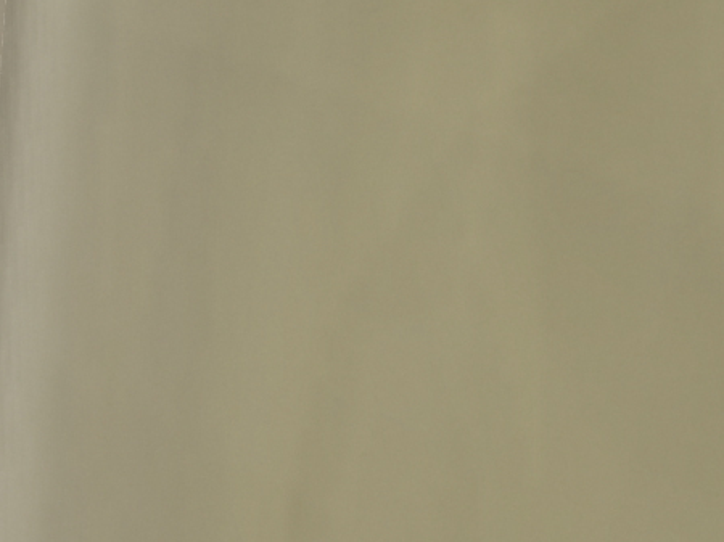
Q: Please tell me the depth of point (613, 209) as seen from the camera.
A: The camera is 0.419 metres from point (613, 209).
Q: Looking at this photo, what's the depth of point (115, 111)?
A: Maybe 0.432 metres.
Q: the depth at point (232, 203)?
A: Somewhere near 0.435 metres.
